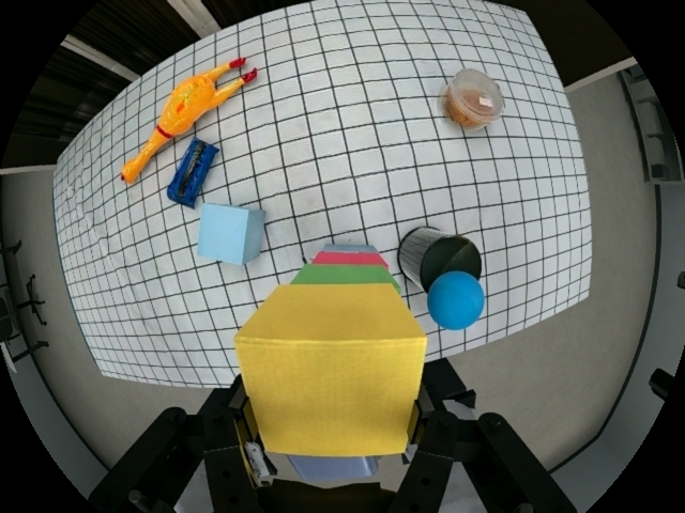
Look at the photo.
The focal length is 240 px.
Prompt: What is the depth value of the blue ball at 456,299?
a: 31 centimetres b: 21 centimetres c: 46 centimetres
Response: b

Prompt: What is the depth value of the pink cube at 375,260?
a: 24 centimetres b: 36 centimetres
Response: a

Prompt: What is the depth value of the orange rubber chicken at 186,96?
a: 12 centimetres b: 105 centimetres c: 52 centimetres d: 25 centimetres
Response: d

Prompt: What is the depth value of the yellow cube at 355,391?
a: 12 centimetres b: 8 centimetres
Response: b

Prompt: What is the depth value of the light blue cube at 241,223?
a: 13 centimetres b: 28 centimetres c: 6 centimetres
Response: b

